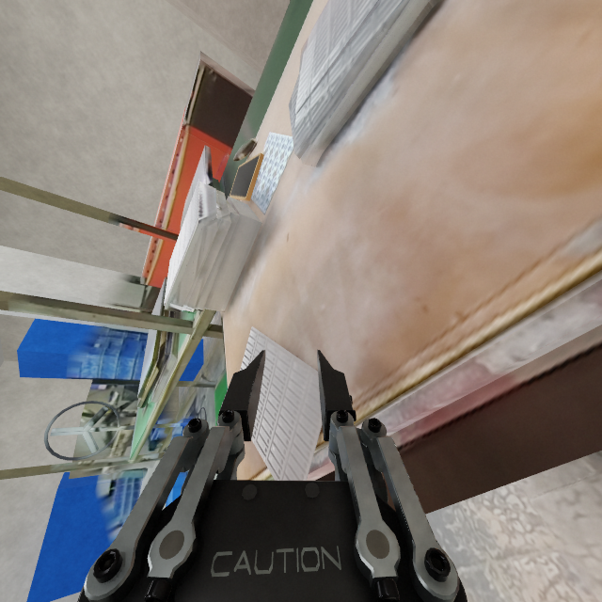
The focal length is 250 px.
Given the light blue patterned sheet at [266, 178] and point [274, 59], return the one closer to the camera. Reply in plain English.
The light blue patterned sheet at [266, 178] is closest.
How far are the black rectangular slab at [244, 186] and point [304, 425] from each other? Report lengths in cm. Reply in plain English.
47.7 centimetres
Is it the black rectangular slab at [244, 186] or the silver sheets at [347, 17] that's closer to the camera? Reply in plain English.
The silver sheets is closer.
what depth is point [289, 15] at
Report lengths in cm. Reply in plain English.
Depth: 76.7 centimetres.
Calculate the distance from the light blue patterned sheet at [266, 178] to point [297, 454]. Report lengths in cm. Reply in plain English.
Somewhere around 43.1 centimetres.
